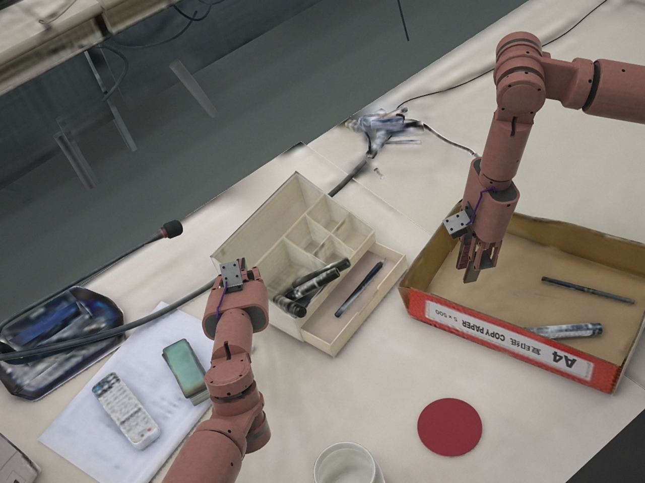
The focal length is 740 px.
the dark cylinder located at (294, 294) camera distance = 118.7 cm.
the white remote control located at (135, 429) camera distance = 110.6 cm.
the red round coaster located at (454, 416) camera distance = 105.8 cm.
